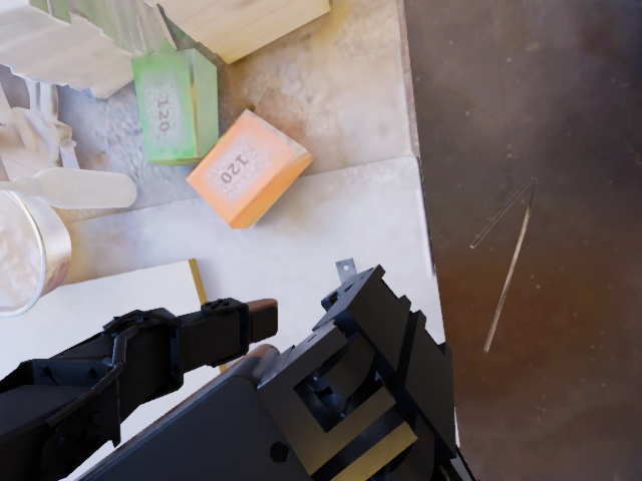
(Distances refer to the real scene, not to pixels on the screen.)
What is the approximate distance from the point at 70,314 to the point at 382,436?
403 mm

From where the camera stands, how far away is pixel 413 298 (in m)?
0.25

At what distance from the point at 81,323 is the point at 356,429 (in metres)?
0.39

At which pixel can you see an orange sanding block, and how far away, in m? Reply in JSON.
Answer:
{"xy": [234, 174], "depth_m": 0.225}

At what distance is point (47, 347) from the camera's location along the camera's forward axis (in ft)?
1.08

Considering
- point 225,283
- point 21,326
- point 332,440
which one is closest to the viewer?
point 332,440

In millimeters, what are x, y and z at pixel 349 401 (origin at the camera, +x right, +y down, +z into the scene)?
(8, 44, 71)

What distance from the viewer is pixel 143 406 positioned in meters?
0.31

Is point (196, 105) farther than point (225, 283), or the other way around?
point (225, 283)

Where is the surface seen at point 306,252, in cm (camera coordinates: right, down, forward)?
(-1.4, 1.1, 26.0)

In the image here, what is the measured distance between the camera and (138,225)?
11.51 inches

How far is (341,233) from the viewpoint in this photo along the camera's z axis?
0.823 ft

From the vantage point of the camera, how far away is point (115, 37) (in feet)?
0.73

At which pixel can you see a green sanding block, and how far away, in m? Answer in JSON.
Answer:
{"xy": [185, 131], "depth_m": 0.236}

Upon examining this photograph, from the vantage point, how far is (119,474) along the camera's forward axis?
0.231ft

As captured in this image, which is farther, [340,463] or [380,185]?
[380,185]

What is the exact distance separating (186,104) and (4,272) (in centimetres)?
26.8

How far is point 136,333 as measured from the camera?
12.9 centimetres

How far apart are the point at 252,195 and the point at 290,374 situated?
17.7cm
